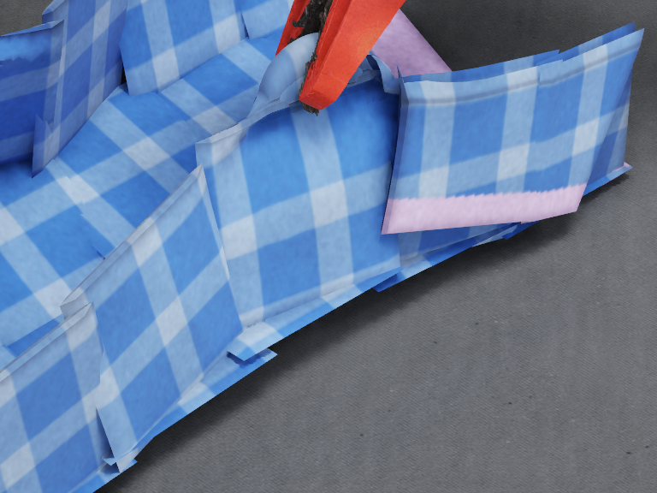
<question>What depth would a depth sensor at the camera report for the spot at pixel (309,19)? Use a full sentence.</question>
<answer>The depth at the spot at pixel (309,19) is 888 mm.</answer>
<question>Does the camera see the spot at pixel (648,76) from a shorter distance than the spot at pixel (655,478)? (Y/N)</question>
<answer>N</answer>
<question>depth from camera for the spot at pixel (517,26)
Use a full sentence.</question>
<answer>The camera is separated from the spot at pixel (517,26) by 1094 mm.</answer>
